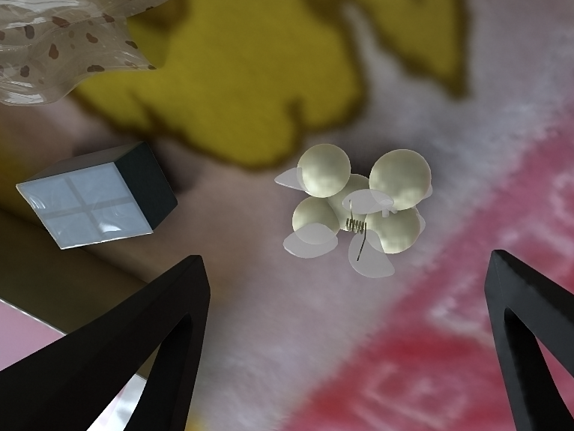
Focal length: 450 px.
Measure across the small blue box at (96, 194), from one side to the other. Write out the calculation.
Actual span: about 3.4 cm
Opposite edges: (87, 153), (108, 241)
Span in the image = sqrt((108 - 87)^2 + (241 - 153)^2) = 90 px
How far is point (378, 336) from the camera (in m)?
0.203
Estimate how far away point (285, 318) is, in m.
0.204
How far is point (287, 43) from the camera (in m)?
0.149
